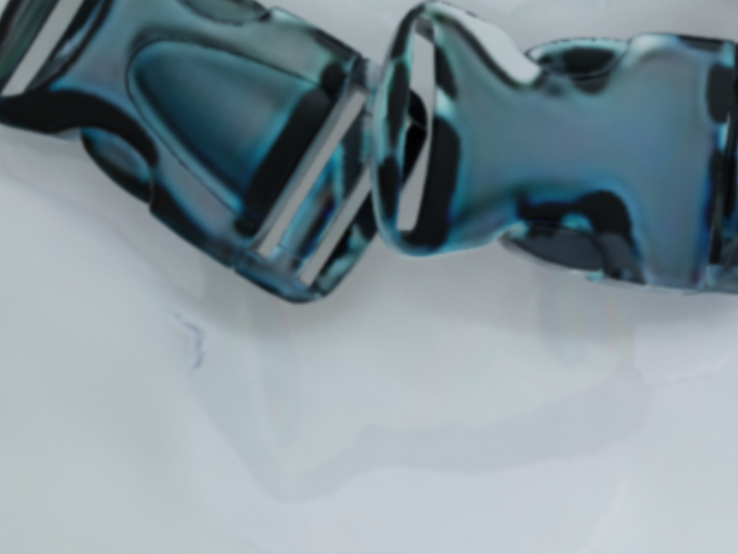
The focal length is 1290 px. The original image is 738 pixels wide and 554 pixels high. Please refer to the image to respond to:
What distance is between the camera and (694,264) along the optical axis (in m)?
0.136

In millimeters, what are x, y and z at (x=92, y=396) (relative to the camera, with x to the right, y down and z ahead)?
(-32, 14, 154)

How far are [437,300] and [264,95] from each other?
0.030 meters

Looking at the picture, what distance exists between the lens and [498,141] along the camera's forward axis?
0.439 feet

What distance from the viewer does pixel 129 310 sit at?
0.504 ft

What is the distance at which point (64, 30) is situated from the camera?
0.154 m

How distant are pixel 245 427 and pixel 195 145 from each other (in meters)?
0.033

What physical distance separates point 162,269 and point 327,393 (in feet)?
0.079

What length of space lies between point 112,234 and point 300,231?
0.025 m

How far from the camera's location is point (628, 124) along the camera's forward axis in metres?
0.135

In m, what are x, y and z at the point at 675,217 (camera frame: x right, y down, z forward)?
(0.033, -0.006, 0.135)

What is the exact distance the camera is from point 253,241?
0.145 meters

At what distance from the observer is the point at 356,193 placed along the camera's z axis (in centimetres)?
15.1

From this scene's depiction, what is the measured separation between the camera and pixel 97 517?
0.505 ft

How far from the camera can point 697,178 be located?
13.6 centimetres

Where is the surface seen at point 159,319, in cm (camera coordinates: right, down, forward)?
(-2.4, 0.5, 15.3)
